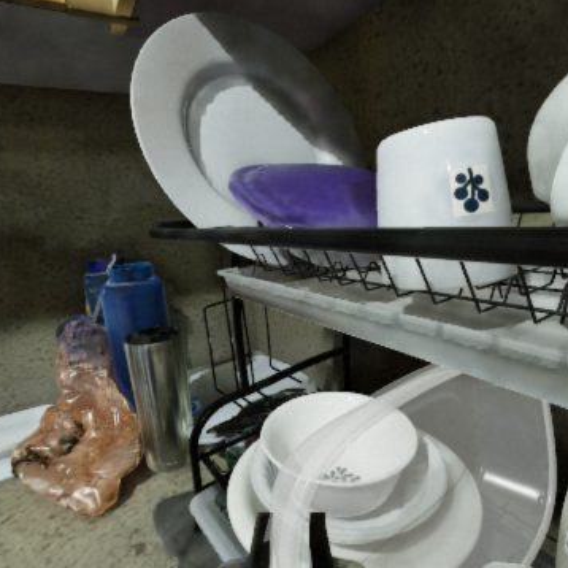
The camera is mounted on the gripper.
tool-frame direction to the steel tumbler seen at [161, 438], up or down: down
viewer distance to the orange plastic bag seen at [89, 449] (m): 0.499
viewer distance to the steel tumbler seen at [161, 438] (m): 0.501
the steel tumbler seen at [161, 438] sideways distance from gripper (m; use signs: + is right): -0.176
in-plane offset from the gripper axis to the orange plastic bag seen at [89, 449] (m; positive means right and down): (-0.271, 0.101)
